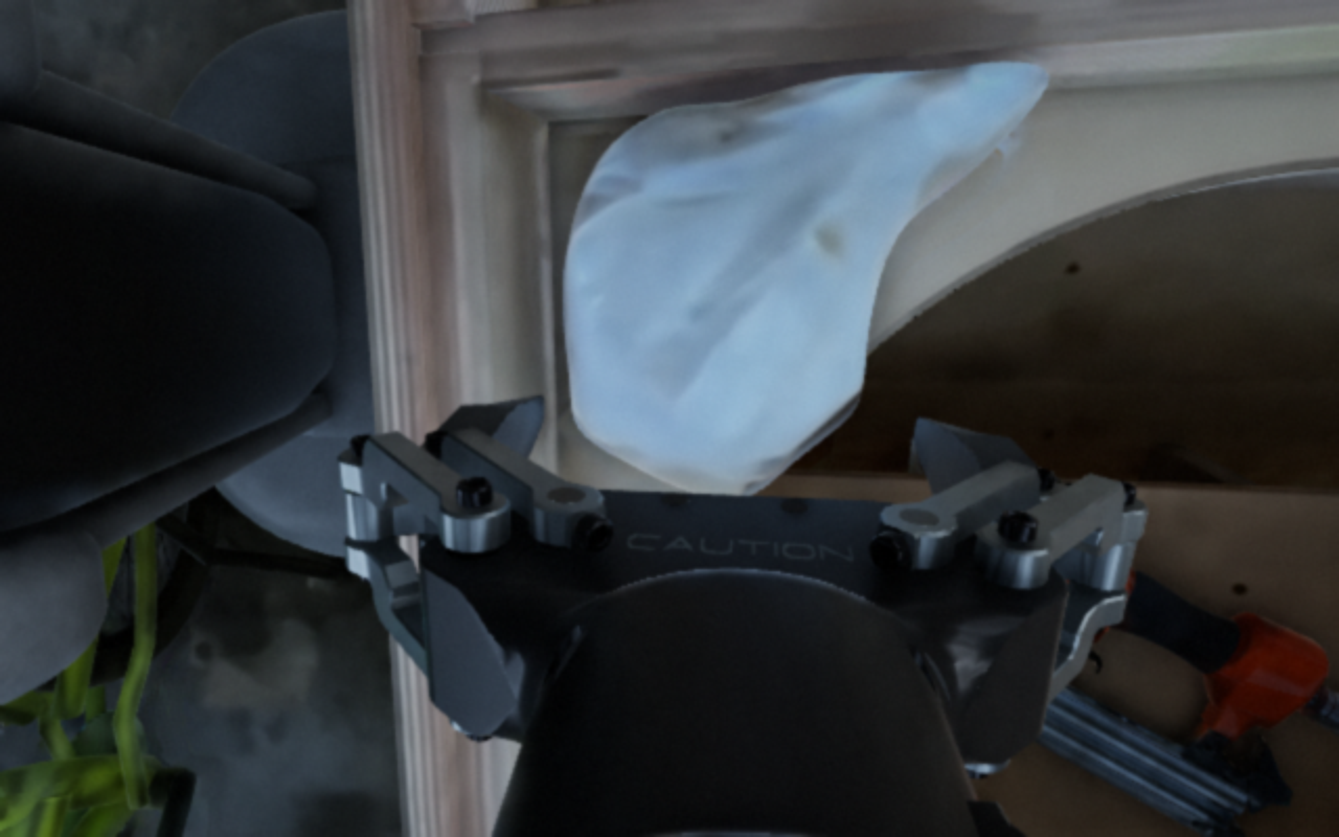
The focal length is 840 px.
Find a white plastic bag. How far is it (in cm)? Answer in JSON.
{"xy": [737, 199], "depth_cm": 22.9}
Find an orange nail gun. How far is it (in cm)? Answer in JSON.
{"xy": [1277, 681], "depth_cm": 50.9}
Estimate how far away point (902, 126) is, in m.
0.217
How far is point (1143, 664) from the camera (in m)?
0.568
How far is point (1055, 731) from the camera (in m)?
0.558
